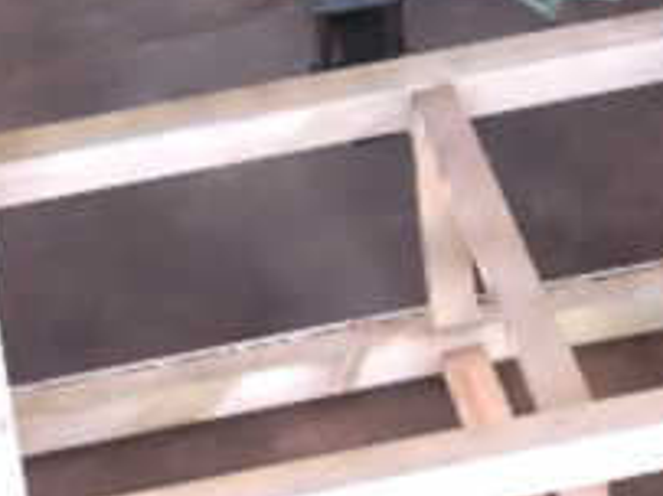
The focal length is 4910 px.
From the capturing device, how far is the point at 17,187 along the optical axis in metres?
4.172

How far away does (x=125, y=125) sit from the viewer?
13.730 ft

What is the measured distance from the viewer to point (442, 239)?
4.296m

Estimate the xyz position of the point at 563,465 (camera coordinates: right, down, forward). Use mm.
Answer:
(177, 166, 3753)

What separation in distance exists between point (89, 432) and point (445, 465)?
659 millimetres

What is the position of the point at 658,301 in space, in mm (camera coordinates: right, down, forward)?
(291, 48, 4364)

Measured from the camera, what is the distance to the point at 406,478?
3731mm

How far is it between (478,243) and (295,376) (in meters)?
0.390

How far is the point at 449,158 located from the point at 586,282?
0.330 metres

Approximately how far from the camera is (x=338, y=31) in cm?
457.7

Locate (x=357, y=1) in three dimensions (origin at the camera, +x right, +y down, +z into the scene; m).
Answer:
(0.024, -0.229, 4.567)

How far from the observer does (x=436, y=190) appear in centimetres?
426.7

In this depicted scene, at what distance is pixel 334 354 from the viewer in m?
4.328

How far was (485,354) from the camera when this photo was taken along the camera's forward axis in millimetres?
4336

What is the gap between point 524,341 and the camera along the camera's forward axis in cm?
387.0
